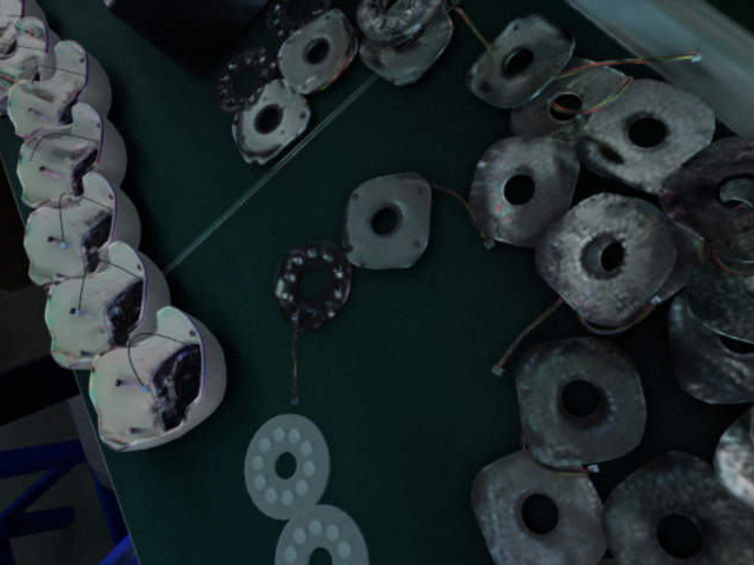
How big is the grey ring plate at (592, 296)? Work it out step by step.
Physical size ~ 6.3 cm
Edges: (569, 210), (652, 310)
Size in pixels = sqrt((652 - 569)**2 + (310 - 210)**2) = 130 px
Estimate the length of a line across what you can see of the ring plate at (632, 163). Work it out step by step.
Physical size ~ 6.0 cm
Edges: (602, 175), (689, 90)
Size in pixels = sqrt((689 - 602)**2 + (175 - 90)**2) = 122 px
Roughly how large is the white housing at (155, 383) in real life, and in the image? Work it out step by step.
Physical size ~ 8.9 cm
Edges: (97, 425), (216, 340)
Size in pixels = sqrt((216 - 97)**2 + (425 - 340)**2) = 146 px
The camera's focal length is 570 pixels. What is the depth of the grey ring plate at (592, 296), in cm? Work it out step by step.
Distance = focal length * physical size / size in pixels = 570 * 6.3 / 130 = 27.6 cm
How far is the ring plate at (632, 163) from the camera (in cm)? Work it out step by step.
Distance = focal length * physical size / size in pixels = 570 * 6.0 / 122 = 28.0 cm
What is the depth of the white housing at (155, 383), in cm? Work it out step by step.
Distance = focal length * physical size / size in pixels = 570 * 8.9 / 146 = 34.7 cm
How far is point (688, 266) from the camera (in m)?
0.26
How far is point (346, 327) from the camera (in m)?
0.34
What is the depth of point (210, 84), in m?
0.44
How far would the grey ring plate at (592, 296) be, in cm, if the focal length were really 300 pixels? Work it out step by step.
Distance = focal length * physical size / size in pixels = 300 * 6.3 / 130 = 14.5 cm
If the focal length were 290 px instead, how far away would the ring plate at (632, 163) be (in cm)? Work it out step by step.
Distance = focal length * physical size / size in pixels = 290 * 6.0 / 122 = 14.3 cm
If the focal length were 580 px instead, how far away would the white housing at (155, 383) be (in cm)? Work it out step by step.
Distance = focal length * physical size / size in pixels = 580 * 8.9 / 146 = 35.4 cm
